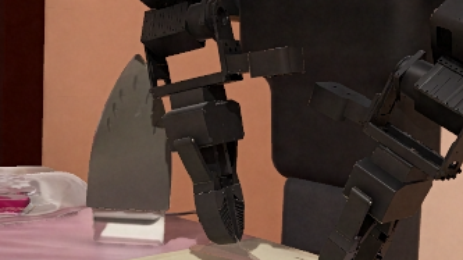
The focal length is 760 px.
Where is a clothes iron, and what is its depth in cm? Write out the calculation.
Position in the image: (141, 150)
Opposite edges: (125, 244), (137, 54)
Size in pixels = sqrt((137 - 125)^2 + (244 - 54)^2) = 190 px
Physical size: about 25.7 cm
Depth = focal length * physical size / size in pixels = 760 * 25.7 / 190 = 102.8 cm
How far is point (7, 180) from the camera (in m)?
1.249
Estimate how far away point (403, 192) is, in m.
0.769
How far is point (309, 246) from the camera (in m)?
1.109
